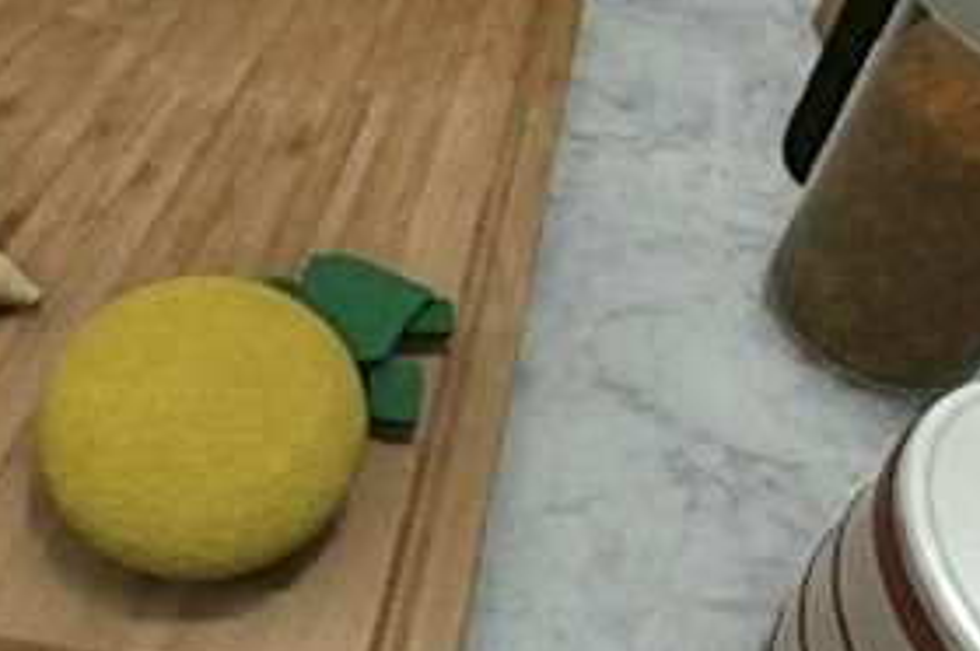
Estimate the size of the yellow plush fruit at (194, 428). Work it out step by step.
True span ~ 10.7 cm
Edges: (39, 457), (423, 386)
Apparent span = sqrt((423 - 39)**2 + (457 - 386)**2) = 391 px
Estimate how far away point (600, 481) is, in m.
0.330
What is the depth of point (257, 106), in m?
0.412
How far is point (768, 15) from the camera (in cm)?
57.4
